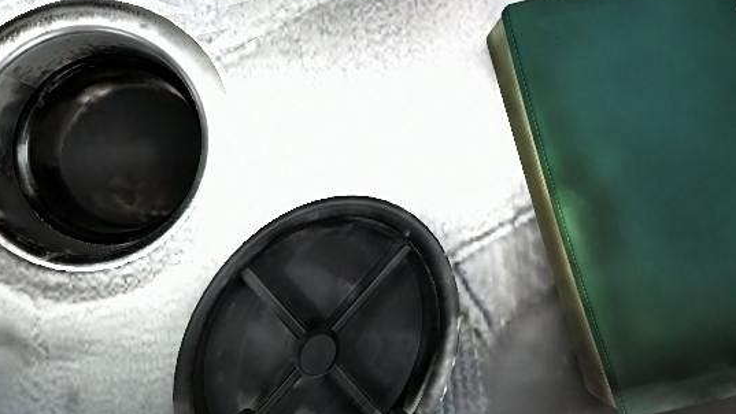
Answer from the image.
> Depth order question: does the surface at 559,71 come after the surface at 214,45 going away from the camera? Reply YES or NO.
NO
> Give an estimate of the distance between the surface at 559,71 and the surface at 254,314.
Looks like 12.6 cm.
> What distance separates the surface at 254,314 from the camera?
Somewhere near 15.9 cm.
> For this image, determine the depth of the surface at 705,121.
15.2 cm from the camera.
